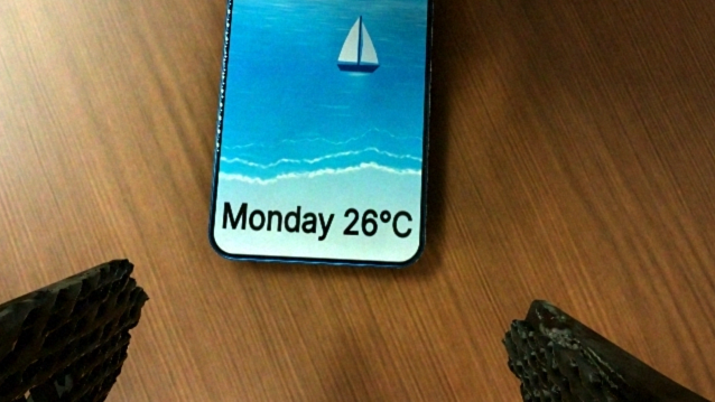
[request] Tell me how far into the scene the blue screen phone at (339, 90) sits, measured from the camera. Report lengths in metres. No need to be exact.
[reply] about 0.16 m
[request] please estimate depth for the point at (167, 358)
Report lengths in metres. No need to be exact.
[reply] about 0.15 m
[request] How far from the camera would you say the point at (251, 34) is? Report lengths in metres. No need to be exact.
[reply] about 0.16 m
